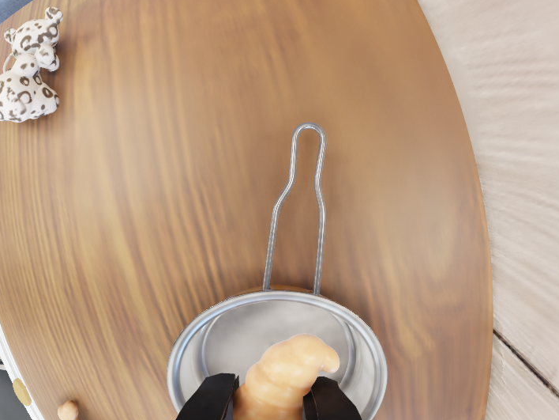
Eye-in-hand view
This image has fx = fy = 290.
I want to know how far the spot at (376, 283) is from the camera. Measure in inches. 5.6 inches
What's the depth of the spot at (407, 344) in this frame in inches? 5.6 inches
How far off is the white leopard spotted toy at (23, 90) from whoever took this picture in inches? 4.2 inches
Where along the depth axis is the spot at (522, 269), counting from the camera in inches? 4.5 inches
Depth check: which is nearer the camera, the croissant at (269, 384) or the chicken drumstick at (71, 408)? The croissant
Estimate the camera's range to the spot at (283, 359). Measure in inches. 3.9 inches
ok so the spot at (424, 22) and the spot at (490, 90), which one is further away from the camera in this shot The spot at (424, 22)
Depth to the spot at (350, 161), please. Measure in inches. 5.5 inches
